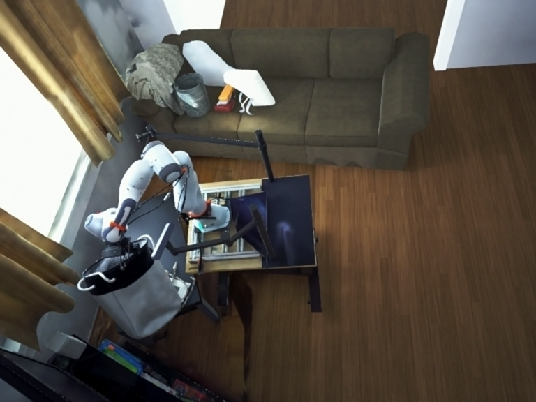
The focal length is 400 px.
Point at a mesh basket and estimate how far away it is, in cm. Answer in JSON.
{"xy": [190, 87], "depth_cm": 330.5}
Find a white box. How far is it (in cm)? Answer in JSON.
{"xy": [66, 347], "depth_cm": 220.8}
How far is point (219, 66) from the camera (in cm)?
326.9
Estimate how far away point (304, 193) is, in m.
2.441
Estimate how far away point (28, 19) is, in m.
2.085
